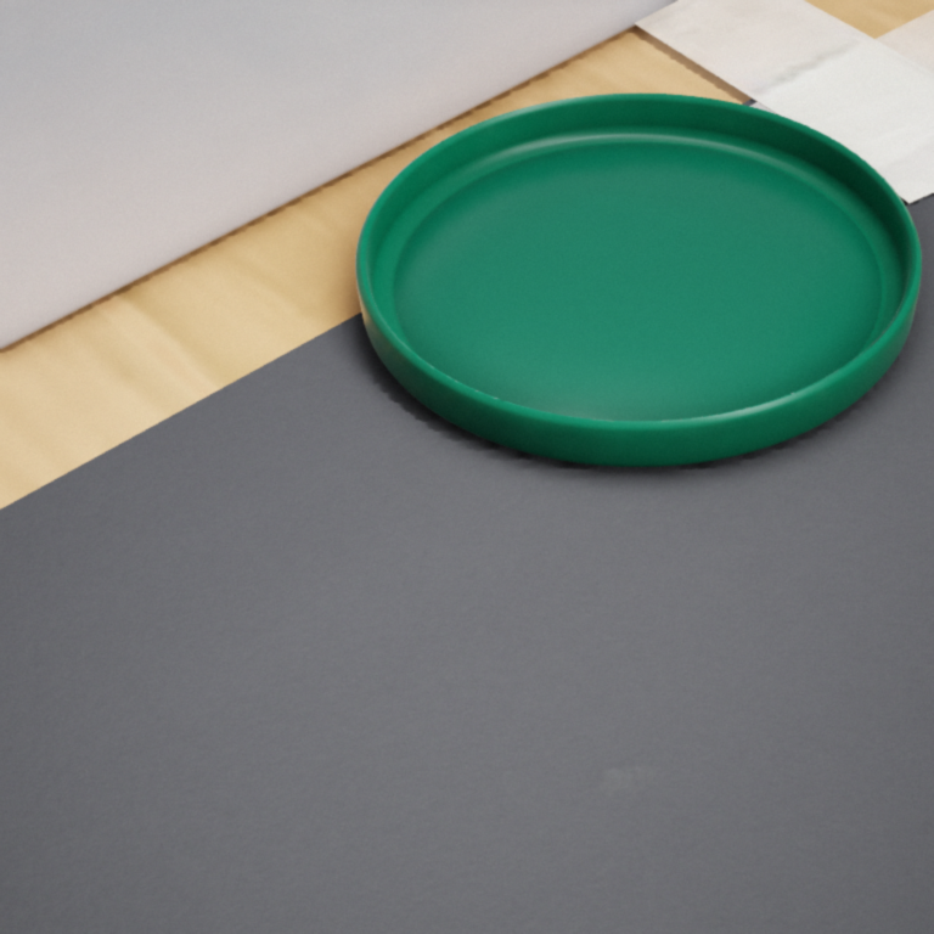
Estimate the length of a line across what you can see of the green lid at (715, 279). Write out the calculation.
Real size ≈ 8.8 cm
Edges: (356, 279), (920, 279)
Size in pixels = 920 − 356 = 564 px
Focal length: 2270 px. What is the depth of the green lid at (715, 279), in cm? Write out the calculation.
Distance = focal length × real size / size in pixels = 2270 × 8.8 / 564 = 35.4 cm
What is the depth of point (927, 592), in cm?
30.5
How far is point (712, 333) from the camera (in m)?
0.341
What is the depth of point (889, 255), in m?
0.357
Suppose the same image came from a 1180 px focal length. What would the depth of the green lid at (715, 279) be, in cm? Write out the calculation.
Distance = focal length × real size / size in pixels = 1180 × 8.8 / 564 = 18.4 cm
